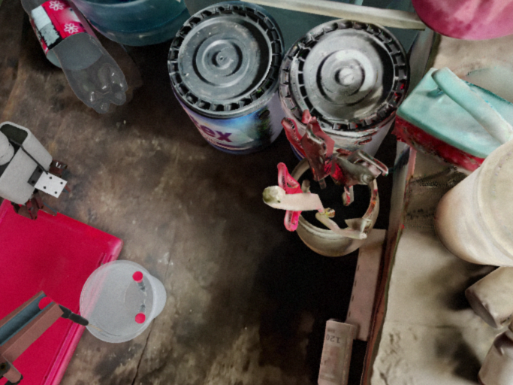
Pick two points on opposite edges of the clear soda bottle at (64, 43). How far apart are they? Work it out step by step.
True span ≈ 9.4 cm
Opposite edges: (46, 56), (89, 26)
Span in pixels = √((89 − 46)² + (56 − 26)²) = 52 px
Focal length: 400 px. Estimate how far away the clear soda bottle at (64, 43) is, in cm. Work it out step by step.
Distance = focal length × true span ÷ span in pixels = 400 × 9.4 ÷ 52 = 72.3 cm
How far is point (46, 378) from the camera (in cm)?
64.9
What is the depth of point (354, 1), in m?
0.643
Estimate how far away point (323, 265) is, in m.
0.662
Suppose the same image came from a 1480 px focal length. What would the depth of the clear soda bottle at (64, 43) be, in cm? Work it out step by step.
Distance = focal length × true span ÷ span in pixels = 1480 × 9.4 ÷ 52 = 267.5 cm
